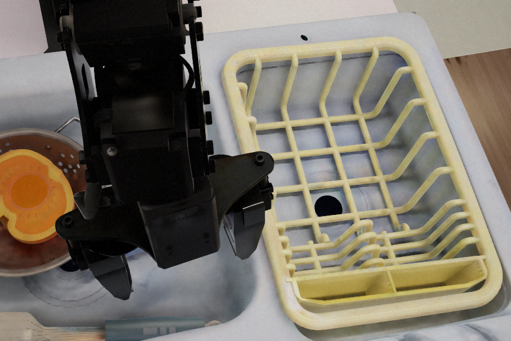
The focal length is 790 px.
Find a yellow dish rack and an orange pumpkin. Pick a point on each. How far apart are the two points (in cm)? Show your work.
Yellow dish rack: pixel (371, 299), depth: about 42.7 cm
Orange pumpkin: pixel (18, 194), depth: about 47.1 cm
Offset across the image: about 21.0 cm
Depth offset = 47.1 - 42.7 = 4.4 cm
Total distance = sqrt(offset across the image^2 + depth offset^2) = sqrt(21.0^2 + 4.4^2) = 21.5 cm
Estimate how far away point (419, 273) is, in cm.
45.5
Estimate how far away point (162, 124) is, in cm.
27.4
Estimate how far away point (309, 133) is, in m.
0.549
